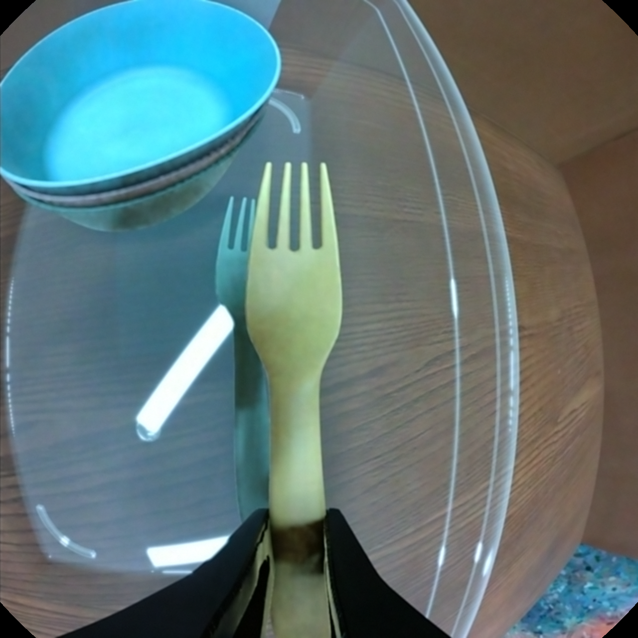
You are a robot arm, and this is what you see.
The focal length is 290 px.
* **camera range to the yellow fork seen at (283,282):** 0.078 metres.
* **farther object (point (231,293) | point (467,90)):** Point (467,90).
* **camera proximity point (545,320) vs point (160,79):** Point (160,79).
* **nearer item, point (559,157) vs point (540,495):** Point (540,495).
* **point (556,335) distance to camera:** 0.257 metres.
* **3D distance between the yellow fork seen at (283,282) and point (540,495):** 0.374 metres.
